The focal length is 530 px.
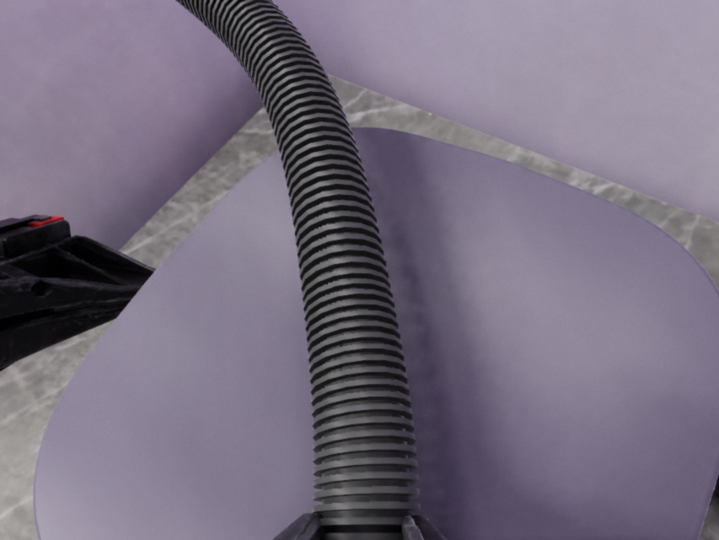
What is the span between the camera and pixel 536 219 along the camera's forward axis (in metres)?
0.186

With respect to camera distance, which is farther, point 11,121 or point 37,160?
point 37,160

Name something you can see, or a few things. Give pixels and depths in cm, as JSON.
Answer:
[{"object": "dark grey ribbed tube", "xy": [313, 124], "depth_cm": 16.8}]

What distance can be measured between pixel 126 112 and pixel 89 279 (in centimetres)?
37.8

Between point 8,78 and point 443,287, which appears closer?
point 443,287

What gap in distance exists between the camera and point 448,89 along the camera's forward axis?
0.601m

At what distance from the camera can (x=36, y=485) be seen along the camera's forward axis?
0.185 m

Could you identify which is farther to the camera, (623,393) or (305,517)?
(623,393)

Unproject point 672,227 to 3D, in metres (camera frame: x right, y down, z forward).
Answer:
(0.299, -0.041, 0.491)

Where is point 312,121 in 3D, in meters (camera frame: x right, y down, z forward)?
(-0.015, -0.048, 0.170)

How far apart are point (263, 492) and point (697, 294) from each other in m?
0.148

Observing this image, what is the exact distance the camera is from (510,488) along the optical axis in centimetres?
14.6

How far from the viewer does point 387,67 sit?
0.647 m

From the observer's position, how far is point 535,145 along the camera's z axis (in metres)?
0.577

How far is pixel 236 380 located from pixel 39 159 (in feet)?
1.715

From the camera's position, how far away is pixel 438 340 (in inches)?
6.83

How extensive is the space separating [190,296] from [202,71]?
1.796 ft

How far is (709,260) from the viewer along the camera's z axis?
0.466 m
